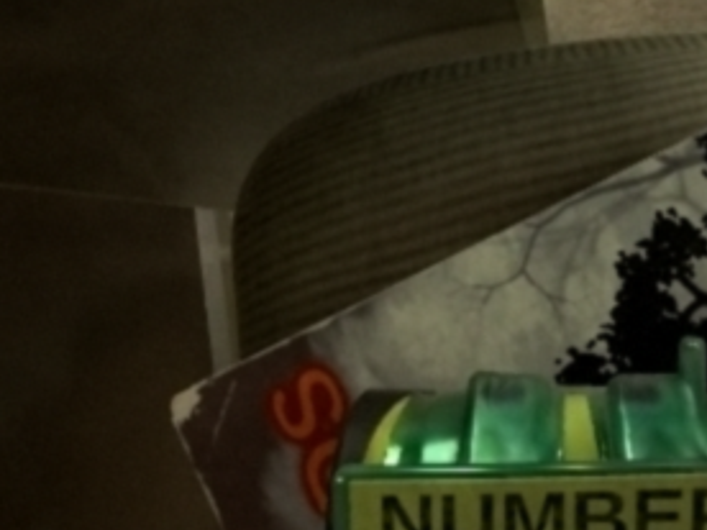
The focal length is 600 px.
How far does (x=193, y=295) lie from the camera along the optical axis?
34.31 inches

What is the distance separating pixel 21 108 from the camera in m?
0.342

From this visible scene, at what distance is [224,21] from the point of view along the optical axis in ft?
0.830

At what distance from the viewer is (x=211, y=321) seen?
0.894m

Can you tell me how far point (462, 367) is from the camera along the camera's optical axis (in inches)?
4.67

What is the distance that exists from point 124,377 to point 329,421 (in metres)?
0.667

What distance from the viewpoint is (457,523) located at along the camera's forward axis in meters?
0.058

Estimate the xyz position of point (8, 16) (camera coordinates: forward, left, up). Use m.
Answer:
(0.243, 0.107, 0.086)

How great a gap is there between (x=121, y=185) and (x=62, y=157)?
108 mm

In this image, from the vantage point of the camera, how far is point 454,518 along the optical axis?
2.28 inches

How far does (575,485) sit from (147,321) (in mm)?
774

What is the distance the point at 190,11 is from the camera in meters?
0.243

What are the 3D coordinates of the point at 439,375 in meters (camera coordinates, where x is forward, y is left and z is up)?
(0.120, -0.020, -0.022)

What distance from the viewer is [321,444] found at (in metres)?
0.127

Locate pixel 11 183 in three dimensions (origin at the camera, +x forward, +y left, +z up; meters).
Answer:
(0.502, 0.215, 0.060)
